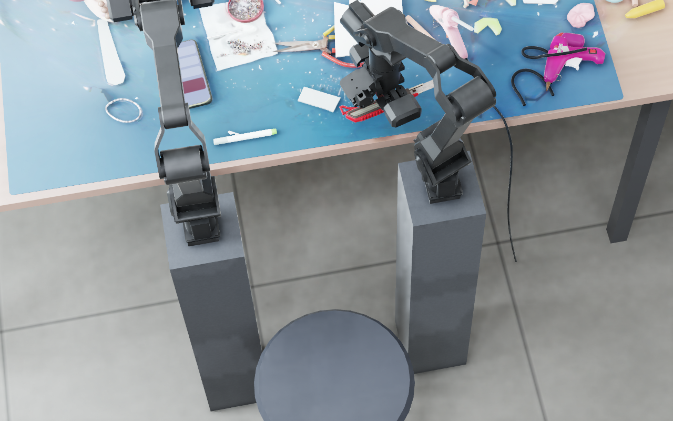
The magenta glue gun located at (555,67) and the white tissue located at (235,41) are 0.6 m apart.
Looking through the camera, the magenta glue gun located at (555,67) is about 2.9 m away.
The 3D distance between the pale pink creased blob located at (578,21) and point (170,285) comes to 1.2 m.
